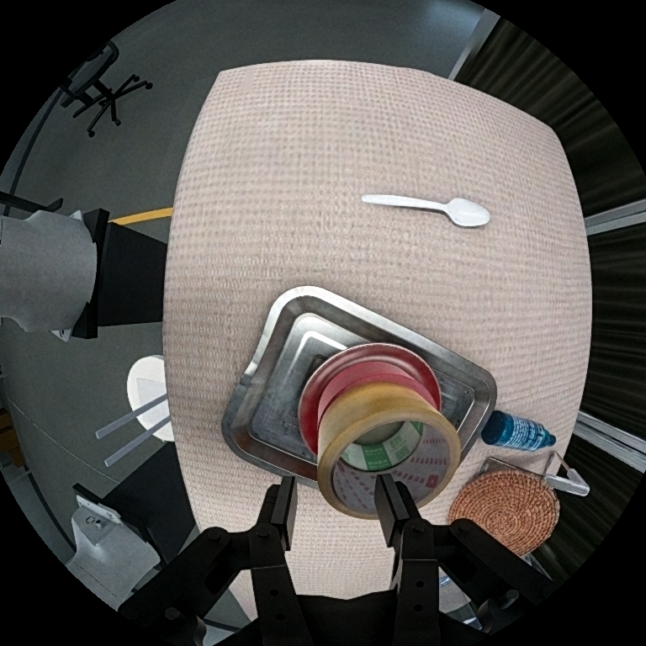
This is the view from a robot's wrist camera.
[request] Suppose you drive the end effector forward by 30 cm. Would you still come up short of the white plastic spoon?
[reply] no
[request] Do I correct left or right to get aligned with the white plastic spoon?
[reply] right
[request] In the image seen by the wrist camera, must the arm shift upward or downward to aim at the white plastic spoon?
[reply] up
[request] Side offset from my fingertips to the stand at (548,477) (cm)? Count right as positive.
[reply] 25.5
[request] Q: in the gripper's own frame, how should the end effector translate to align with the point at (116,289) (cm)? Use signs: + is right and up.
[reply] [-29.2, 12.7]
[request] In the left-right direction, how far is the blue bottle located at (503,433) from the fingers (cm)? Count right as positive.
[reply] 18.2
[request] Would you say the point at (475,416) is left or right of the gripper?
[reply] right
